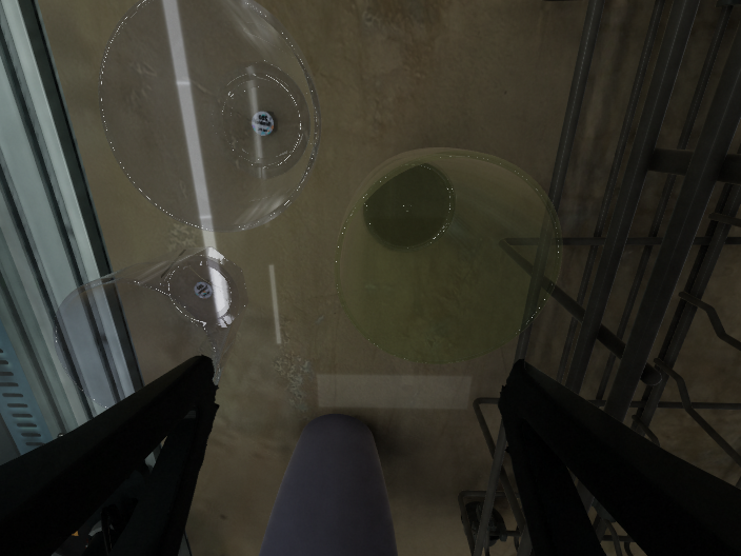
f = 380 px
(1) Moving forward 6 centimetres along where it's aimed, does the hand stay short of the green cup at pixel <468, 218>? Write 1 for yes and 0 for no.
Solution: 1
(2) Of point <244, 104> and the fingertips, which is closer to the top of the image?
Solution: Point <244, 104> is nearer the top of the image than the fingertips.
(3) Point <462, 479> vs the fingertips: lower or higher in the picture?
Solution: Point <462, 479> is lower in the picture.
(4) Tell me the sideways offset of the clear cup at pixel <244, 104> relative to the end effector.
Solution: About 6.5 centimetres to the left.
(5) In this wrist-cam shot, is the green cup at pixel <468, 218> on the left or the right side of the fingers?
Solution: Right for the green cup at pixel <468, 218>.
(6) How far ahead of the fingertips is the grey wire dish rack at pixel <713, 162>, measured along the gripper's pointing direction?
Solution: It's 1.3 centimetres.
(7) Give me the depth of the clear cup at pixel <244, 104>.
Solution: About 21.2 centimetres.
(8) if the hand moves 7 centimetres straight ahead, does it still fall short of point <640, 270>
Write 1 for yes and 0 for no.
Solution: 1
